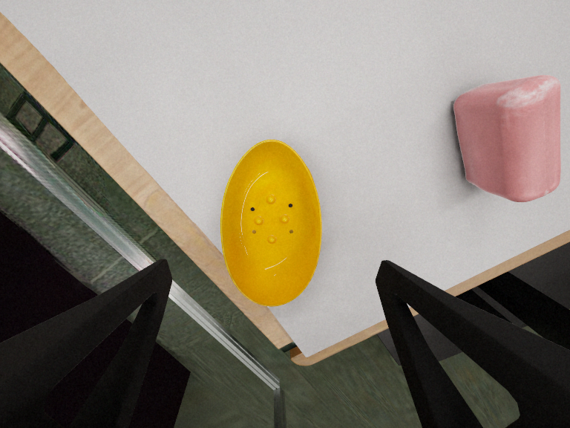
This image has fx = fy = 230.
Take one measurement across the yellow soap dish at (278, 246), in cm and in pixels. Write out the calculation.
Real span ~ 7.2 cm
Edge pixels: (220, 223), (321, 223)
Span in the image = 321 - 220 = 101 px
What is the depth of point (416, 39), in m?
0.170
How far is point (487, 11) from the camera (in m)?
0.164
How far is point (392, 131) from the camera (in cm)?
19.3
